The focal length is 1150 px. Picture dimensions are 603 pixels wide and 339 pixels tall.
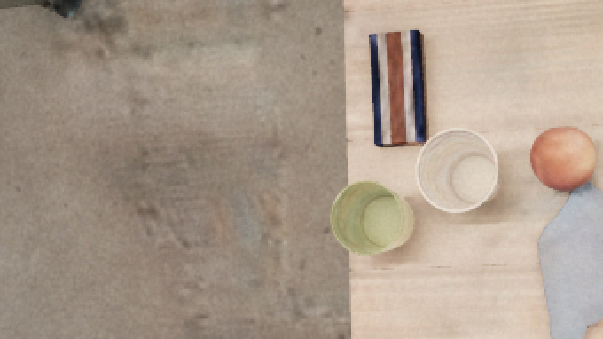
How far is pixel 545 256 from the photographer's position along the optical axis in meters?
1.239

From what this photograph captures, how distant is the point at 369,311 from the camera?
4.272 feet

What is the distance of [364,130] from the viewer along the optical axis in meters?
1.324

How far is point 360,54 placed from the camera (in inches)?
52.53

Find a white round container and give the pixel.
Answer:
[447, 176]

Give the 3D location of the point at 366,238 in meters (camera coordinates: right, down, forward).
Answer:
(0.074, 0.079, 1.300)

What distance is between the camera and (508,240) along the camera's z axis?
125.9 centimetres

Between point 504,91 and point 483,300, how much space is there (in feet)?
0.773

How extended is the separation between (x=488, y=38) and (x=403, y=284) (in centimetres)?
29.5

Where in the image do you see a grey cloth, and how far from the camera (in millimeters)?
(577, 268), 1227 millimeters

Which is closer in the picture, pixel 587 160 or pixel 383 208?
pixel 587 160

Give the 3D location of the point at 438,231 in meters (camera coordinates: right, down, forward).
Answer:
(0.155, 0.070, 1.285)

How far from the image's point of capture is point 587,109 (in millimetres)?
1244

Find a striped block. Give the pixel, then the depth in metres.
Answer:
[407,89], 1.280 metres

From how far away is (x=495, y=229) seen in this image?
1265mm

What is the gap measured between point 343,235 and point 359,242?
0.034 m

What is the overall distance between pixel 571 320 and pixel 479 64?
0.996 feet

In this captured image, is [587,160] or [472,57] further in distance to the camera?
[472,57]

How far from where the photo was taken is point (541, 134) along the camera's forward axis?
120.9 centimetres

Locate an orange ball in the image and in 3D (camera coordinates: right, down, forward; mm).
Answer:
(573, 165), at (284, -4, 1180)
